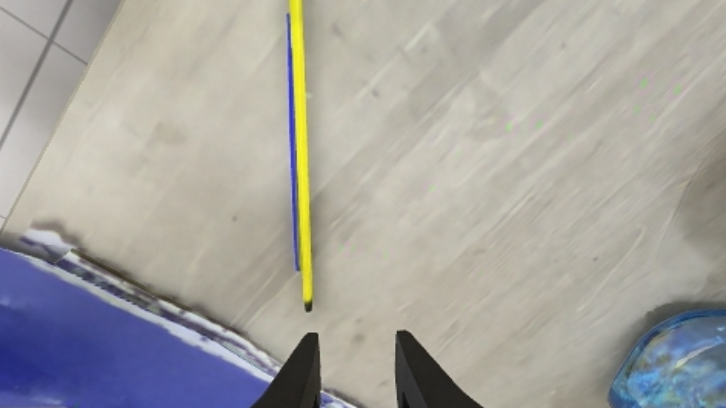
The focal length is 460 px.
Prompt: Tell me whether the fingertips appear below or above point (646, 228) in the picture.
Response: below

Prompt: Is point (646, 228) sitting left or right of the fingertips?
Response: right

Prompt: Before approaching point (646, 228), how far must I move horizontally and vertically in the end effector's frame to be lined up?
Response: 137 mm to the right; 19 mm down

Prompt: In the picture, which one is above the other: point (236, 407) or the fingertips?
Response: the fingertips

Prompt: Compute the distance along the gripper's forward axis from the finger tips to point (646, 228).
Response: 97 mm

